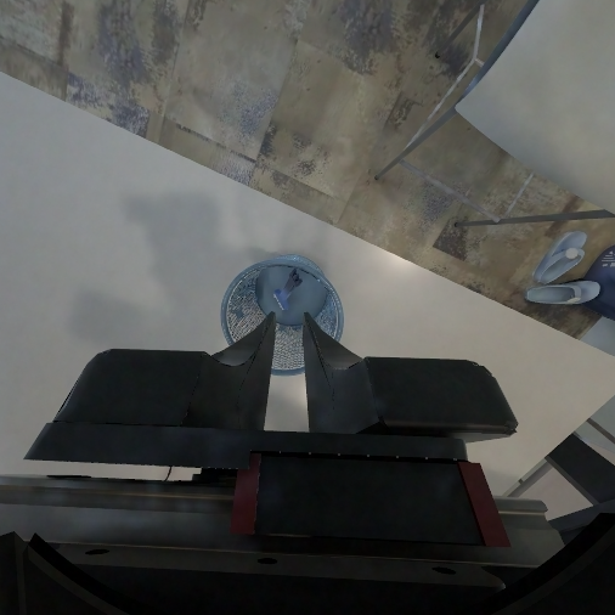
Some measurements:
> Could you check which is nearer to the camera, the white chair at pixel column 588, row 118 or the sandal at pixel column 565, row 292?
The white chair, I think.
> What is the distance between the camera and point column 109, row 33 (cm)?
It's roughly 95.6 cm from the lens.
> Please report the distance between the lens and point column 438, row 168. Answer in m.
About 1.167 m.
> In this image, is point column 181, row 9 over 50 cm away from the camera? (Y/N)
Y
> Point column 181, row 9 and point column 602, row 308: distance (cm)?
Somewhere around 235.9 cm.
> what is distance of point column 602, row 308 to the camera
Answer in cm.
126.2 cm.
